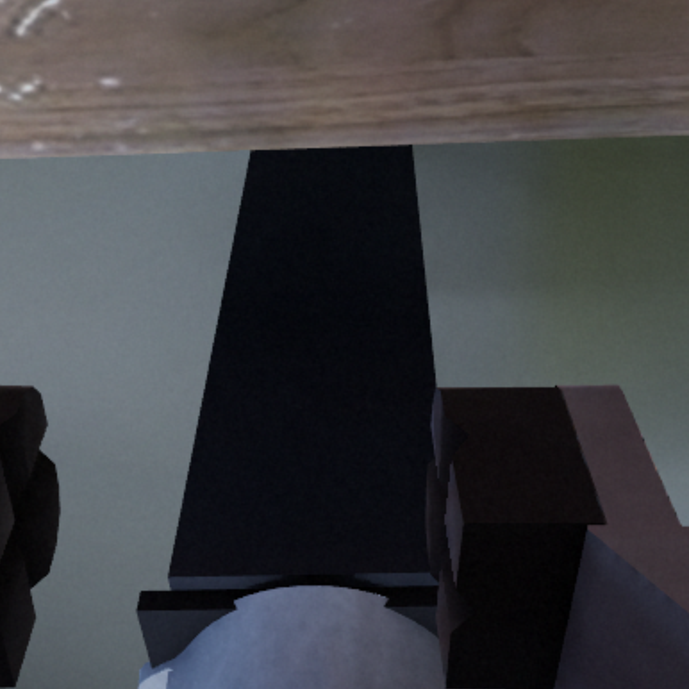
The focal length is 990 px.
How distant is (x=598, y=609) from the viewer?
68 mm

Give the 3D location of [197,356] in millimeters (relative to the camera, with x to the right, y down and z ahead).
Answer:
(-226, 17, 1519)

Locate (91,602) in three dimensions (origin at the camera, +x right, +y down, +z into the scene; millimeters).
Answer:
(-477, 484, 1890)

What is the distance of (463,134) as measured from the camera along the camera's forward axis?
341mm

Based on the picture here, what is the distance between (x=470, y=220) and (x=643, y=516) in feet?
4.329

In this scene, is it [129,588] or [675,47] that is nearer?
[675,47]

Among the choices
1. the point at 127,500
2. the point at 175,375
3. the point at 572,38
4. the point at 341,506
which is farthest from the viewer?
the point at 127,500

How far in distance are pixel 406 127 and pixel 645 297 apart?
117.7 cm

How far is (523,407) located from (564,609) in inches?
0.58

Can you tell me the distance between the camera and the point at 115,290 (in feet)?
4.738

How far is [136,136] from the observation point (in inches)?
13.47

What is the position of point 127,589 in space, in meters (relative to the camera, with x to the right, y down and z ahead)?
(-0.404, 0.455, 1.866)

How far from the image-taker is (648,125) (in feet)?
1.109

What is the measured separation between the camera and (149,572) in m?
1.833

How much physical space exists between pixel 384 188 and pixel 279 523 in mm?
352

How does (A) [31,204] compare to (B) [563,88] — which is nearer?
(B) [563,88]

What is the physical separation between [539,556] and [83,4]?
0.291 meters

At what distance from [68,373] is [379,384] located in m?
1.050

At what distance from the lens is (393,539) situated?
1.651 ft

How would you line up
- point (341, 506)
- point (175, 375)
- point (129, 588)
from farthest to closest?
point (129, 588) > point (175, 375) > point (341, 506)

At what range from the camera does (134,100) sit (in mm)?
334

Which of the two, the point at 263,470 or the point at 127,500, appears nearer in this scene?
the point at 263,470

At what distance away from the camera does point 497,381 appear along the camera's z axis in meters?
1.543
